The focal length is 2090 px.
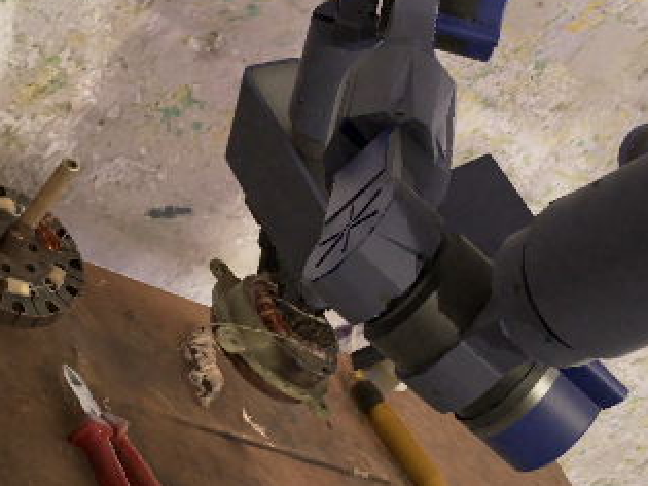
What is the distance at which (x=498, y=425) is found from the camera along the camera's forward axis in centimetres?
96.3

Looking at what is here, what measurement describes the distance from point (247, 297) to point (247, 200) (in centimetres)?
6.8

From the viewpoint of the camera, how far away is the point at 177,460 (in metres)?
1.63

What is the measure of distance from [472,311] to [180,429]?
75.6cm

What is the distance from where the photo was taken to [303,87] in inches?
51.85

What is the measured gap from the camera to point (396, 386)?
2034mm

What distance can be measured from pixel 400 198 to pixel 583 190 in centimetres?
9.7

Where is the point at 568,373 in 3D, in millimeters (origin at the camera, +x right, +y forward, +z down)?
(112, 957, 60)

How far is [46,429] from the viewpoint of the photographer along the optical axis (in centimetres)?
150.6

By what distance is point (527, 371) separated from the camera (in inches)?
37.62

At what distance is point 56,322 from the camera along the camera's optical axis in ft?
5.19

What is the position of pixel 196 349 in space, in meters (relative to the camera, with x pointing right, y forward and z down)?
(-0.110, 1.794, 0.091)

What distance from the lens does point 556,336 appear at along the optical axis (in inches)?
35.28

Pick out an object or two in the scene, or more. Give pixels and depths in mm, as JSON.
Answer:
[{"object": "red handled pliers", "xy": [110, 468], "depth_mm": 1493}, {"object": "large stator", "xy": [280, 365], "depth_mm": 1421}]

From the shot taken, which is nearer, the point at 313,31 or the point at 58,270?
the point at 313,31

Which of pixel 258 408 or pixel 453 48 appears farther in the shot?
pixel 258 408

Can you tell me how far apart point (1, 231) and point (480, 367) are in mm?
721

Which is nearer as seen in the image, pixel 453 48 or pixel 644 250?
pixel 644 250
